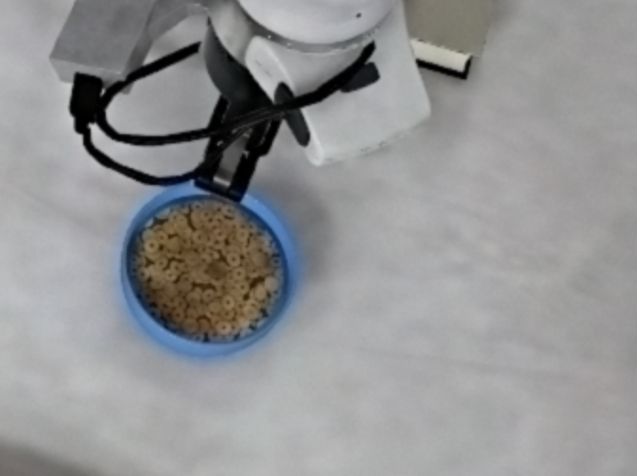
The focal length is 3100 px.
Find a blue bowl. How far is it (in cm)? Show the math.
Location: (180, 286)
Opposite edges: (121, 258), (296, 286)
Apparent span = √((296 - 121)² + (286 - 258)²) = 177 px
True span ≈ 9.9 cm
Depth = focal length × true span / apparent span = 3100 × 9.9 / 177 = 173.4 cm
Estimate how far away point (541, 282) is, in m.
1.78
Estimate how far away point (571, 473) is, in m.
1.74
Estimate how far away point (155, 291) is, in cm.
172.4
